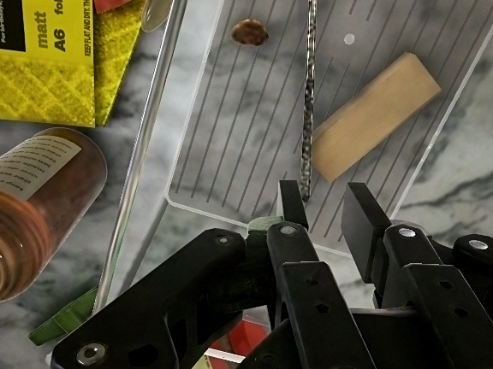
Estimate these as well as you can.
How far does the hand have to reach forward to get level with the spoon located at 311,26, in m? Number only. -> 0.072
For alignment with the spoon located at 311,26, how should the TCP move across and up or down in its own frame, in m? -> 0.004 right, then 0.061 up
